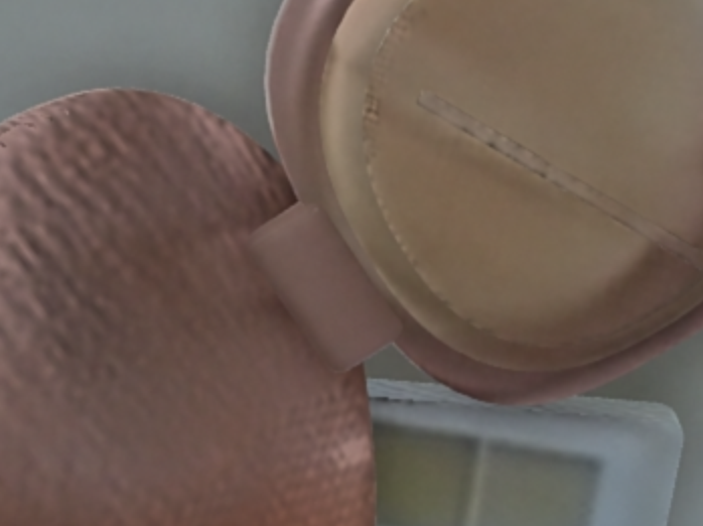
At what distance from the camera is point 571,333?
0.153m

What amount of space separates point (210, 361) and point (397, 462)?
4.0 cm

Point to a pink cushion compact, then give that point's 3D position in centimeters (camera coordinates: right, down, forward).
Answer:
(593, 186), at (3.0, -1.0, 14.6)

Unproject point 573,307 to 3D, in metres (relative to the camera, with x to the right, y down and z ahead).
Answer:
(0.028, 0.006, 0.151)

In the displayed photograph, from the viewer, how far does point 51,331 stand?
0.142m

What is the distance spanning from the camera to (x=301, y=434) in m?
0.165

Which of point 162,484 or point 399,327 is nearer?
point 162,484

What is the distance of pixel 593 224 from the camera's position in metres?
0.148

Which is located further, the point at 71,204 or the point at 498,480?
the point at 498,480

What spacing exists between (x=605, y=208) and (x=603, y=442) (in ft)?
0.153

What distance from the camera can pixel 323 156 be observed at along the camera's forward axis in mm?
163

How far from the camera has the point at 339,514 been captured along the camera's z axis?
16.5cm

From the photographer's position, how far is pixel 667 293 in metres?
0.150

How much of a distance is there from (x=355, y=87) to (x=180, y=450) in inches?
2.01

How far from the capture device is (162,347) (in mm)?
153

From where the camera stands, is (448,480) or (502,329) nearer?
(502,329)

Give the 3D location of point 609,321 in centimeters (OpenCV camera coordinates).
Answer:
(3.3, 0.8, 15.2)

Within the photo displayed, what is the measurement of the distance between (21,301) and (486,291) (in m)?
0.056
